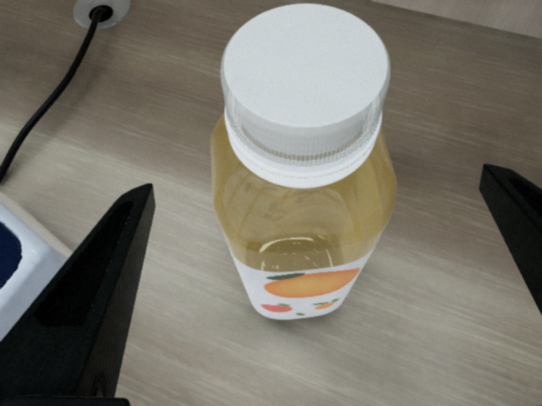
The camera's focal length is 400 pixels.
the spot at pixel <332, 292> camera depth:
18.0 centimeters.
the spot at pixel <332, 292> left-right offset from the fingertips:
Right by 1.5 centimeters.
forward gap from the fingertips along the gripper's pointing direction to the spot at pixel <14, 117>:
19.4 centimeters.
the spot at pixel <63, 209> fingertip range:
22.4 centimeters.
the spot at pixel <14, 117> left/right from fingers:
Left by 20.9 centimeters.
